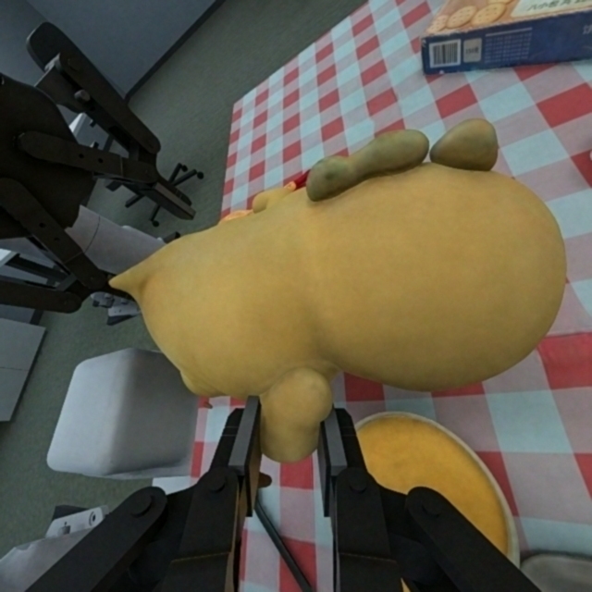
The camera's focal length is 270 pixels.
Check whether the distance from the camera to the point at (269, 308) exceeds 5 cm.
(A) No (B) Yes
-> (B)
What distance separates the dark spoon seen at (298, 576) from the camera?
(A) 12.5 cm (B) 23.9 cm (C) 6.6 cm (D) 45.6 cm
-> (B)
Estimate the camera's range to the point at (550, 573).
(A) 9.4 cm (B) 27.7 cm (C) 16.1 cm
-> (C)
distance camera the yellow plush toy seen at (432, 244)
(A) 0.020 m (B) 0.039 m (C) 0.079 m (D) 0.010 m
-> (C)
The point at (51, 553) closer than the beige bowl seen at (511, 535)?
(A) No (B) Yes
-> (A)
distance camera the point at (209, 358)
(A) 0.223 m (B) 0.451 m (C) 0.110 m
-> (C)
